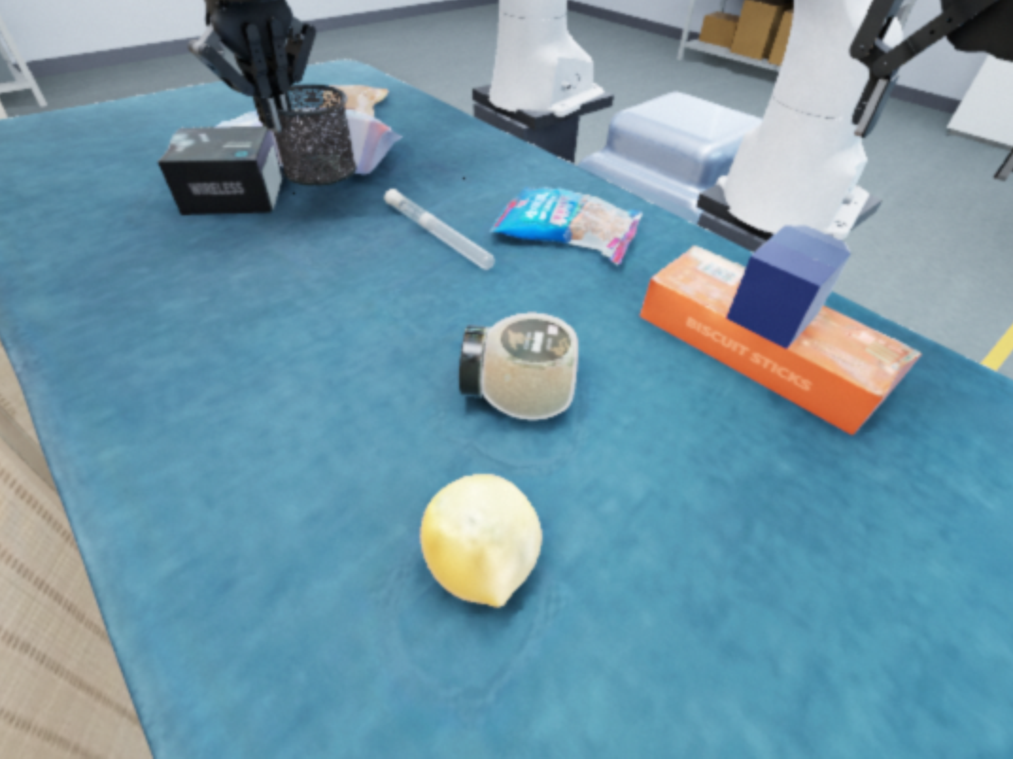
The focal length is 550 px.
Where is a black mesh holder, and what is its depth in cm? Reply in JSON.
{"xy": [305, 172], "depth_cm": 62.9}
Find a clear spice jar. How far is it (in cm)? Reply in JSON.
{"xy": [524, 382], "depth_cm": 42.4}
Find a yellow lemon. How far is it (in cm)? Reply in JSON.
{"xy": [462, 548], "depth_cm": 31.4}
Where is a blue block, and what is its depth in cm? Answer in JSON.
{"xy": [775, 306], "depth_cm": 46.2}
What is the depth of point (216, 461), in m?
0.418
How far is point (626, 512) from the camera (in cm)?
40.6
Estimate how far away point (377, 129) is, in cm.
70.5
